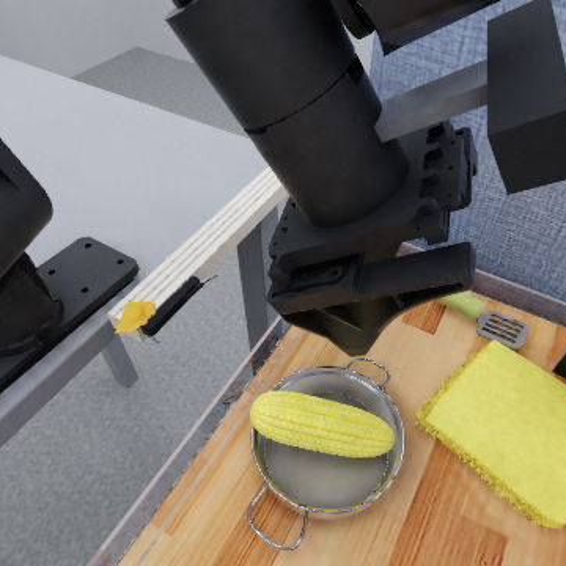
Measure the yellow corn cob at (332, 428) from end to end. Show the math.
True span ≈ 9.6 cm
Edges: (251, 408), (392, 443)
Apparent span = √((392 - 251)² + (443 - 408)²) = 145 px
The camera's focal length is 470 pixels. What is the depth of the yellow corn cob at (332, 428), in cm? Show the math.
Depth = focal length · true span / apparent span = 470 · 9.6 / 145 = 31.1 cm
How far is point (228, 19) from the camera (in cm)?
15.6
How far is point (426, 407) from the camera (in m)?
0.352
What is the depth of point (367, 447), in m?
0.308
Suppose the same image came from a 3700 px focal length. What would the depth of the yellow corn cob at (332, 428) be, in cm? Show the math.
Depth = focal length · true span / apparent span = 3700 · 9.6 / 145 = 245.0 cm
